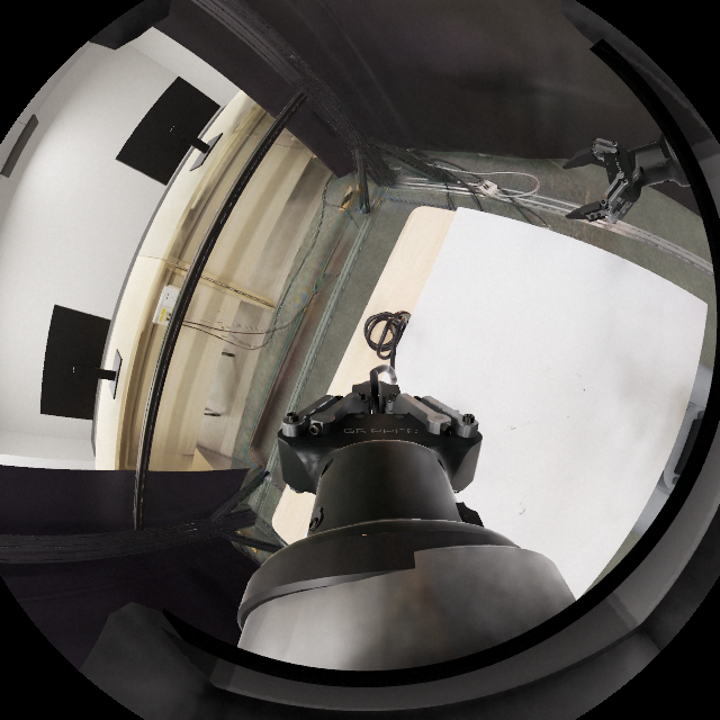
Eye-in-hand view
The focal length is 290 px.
depth from camera for pixel (576, 155)
Options: 11.8 centimetres | 25.9 centimetres | 5.4 centimetres
25.9 centimetres
depth from camera for pixel (351, 479)
Options: 2.2 centimetres | 7.6 centimetres | 3.4 centimetres | 5.1 centimetres
7.6 centimetres
depth from camera for pixel (342, 464)
Options: 20.5 centimetres | 8.7 centimetres | 5.7 centimetres | 13.4 centimetres
8.7 centimetres
depth from camera for pixel (375, 493)
Options: 1.5 centimetres | 6.7 centimetres | 3.1 centimetres | 14.4 centimetres
6.7 centimetres
depth from camera for pixel (496, 648)
(Unit: centimetres)
0.8 centimetres.
depth from camera for pixel (428, 487)
Options: 4.7 centimetres | 7.1 centimetres | 10.7 centimetres
7.1 centimetres
What is the true 3D distance from pixel (576, 155) to pixel (342, 464)?
Options: 25.6 centimetres | 13.4 centimetres | 48.9 centimetres
48.9 centimetres
